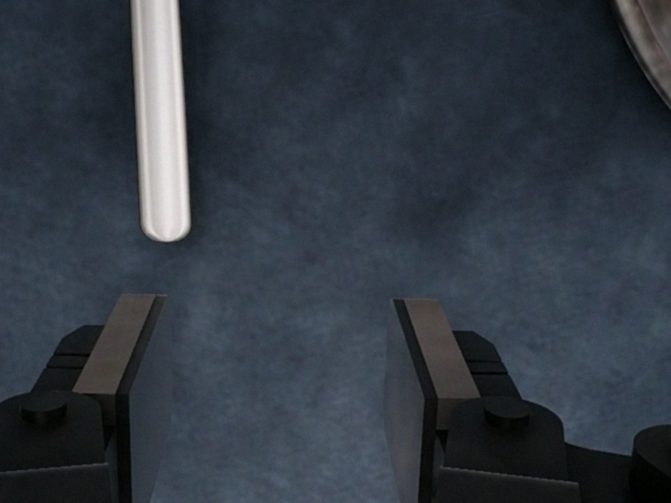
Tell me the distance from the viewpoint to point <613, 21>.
The camera sees point <613, 21> at a depth of 18.6 centimetres.

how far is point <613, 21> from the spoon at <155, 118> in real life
The 3D distance between the spoon at <155, 118> and point <613, 21> comes to 8.2 centimetres.

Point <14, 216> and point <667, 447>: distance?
The vector from point <14, 216> to point <667, 447> has a length of 12.7 centimetres.

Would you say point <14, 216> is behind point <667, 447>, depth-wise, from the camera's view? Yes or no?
Yes

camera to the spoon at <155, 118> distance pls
From where the picture was taken, the spoon at <155, 118> is about 18.4 centimetres away.

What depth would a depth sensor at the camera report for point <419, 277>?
In camera coordinates, point <419, 277> has a depth of 19.9 centimetres.

